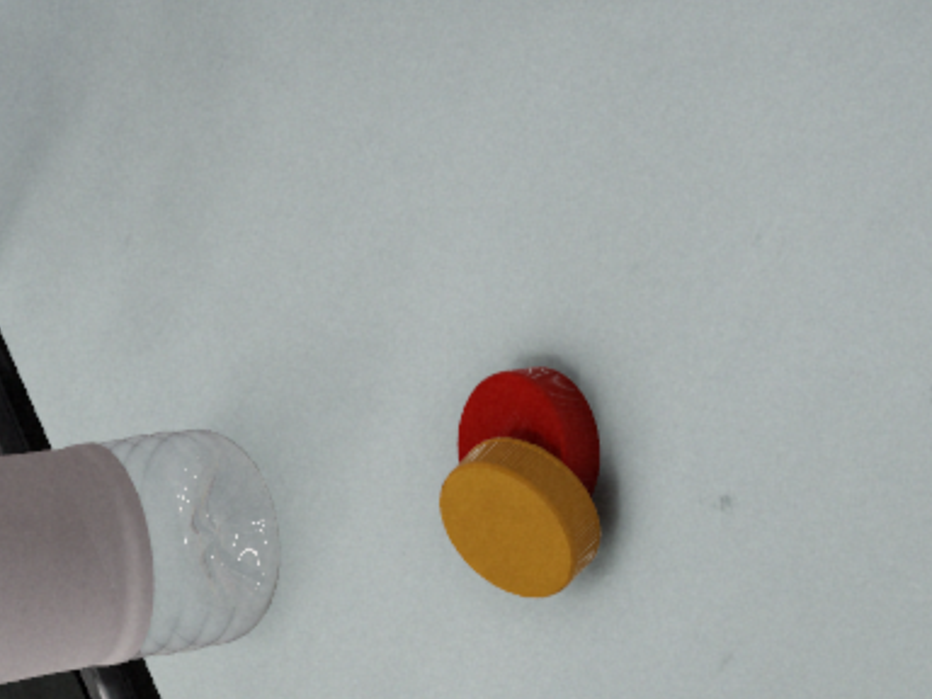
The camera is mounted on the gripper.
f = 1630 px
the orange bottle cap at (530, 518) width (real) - 1.5in
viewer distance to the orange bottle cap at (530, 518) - 15.0in
